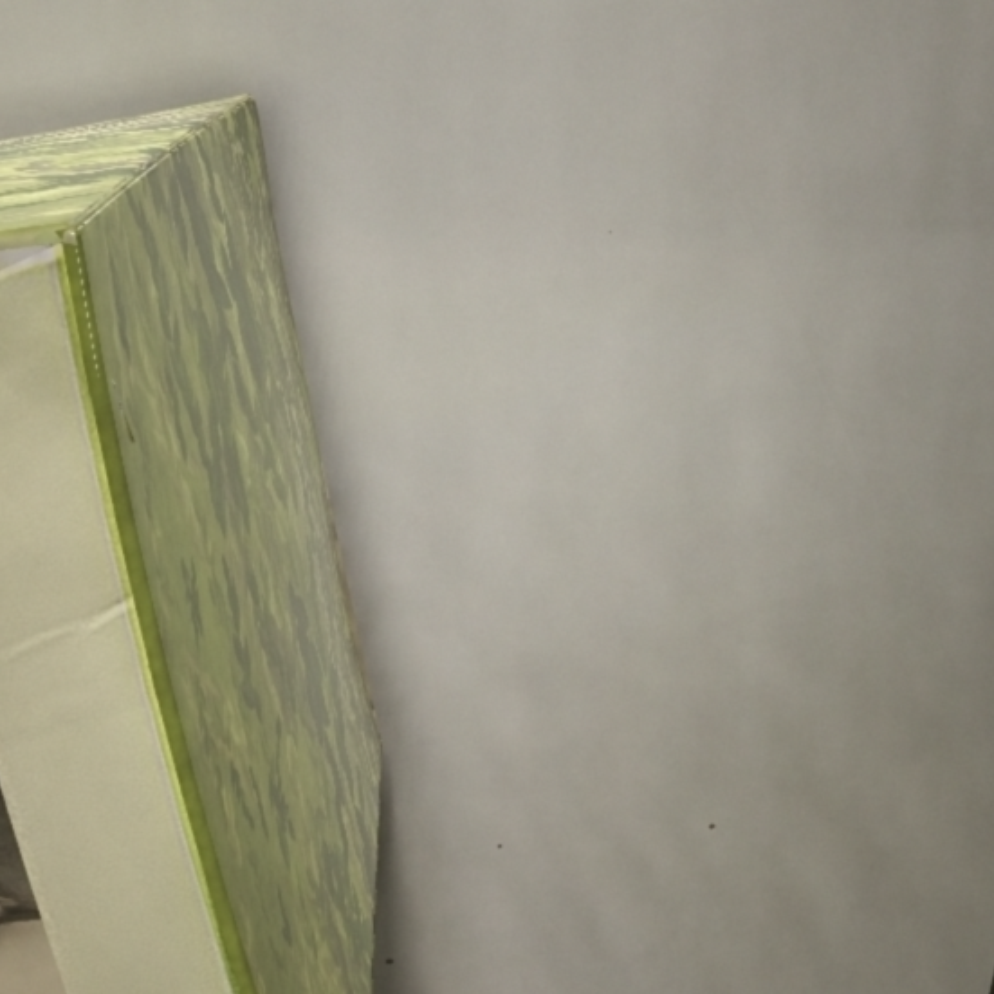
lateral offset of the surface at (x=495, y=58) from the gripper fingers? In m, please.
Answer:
0.015 meters to the right
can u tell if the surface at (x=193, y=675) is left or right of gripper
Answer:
left
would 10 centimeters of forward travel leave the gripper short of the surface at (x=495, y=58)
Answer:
yep
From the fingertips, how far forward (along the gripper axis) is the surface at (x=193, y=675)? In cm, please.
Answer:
around 4.4 centimeters
